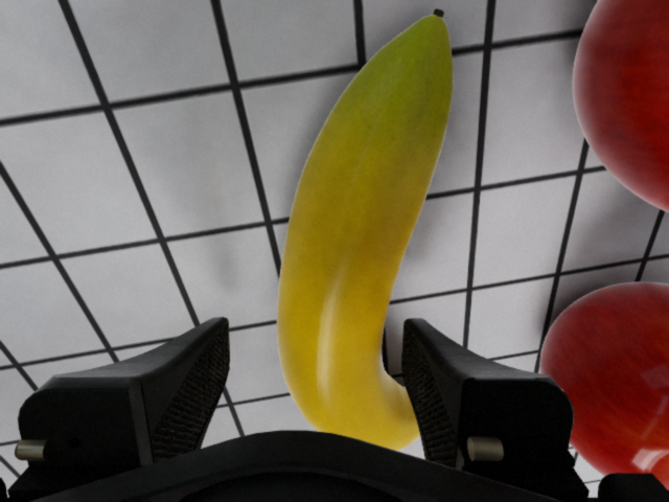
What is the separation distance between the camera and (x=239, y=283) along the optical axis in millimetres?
166

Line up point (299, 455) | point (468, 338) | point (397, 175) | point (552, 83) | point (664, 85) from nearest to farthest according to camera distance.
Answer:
1. point (299, 455)
2. point (664, 85)
3. point (397, 175)
4. point (552, 83)
5. point (468, 338)

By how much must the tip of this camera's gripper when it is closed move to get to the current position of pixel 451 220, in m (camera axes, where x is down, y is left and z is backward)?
(-0.047, -0.052, -0.003)

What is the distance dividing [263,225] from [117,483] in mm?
98

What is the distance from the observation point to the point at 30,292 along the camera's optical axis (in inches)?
6.19

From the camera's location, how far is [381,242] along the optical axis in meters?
0.119

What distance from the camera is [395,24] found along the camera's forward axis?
122 millimetres

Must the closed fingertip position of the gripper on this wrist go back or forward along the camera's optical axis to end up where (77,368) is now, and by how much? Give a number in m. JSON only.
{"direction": "forward", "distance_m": 0.023}

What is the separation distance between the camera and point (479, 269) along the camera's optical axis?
17.5 centimetres

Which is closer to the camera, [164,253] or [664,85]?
[664,85]

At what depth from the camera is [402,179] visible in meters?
0.111

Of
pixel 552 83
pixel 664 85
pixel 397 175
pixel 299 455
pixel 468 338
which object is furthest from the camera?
pixel 468 338

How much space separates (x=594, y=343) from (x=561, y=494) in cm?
8.8

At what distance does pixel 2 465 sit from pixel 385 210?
24.0cm

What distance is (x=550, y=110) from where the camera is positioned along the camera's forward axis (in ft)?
0.463

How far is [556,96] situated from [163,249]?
149 mm

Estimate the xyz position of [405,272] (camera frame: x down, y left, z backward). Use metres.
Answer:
(0.009, -0.029, -0.172)

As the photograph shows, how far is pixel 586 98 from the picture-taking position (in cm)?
10.6

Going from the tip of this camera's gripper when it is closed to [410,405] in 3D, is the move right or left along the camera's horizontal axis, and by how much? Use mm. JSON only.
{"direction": "right", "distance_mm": 41}

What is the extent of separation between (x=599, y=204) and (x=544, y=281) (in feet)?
0.129

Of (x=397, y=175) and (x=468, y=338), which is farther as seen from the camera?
(x=468, y=338)

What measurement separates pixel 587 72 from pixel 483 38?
0.036 metres

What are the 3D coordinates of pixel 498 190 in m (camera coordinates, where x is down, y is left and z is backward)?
(-0.023, -0.062, -0.156)

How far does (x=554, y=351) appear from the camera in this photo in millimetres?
169

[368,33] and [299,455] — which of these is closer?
[299,455]

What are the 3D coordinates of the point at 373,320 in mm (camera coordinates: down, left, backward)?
(23, -13, -137)

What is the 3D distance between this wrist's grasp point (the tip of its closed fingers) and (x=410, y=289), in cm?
4.7
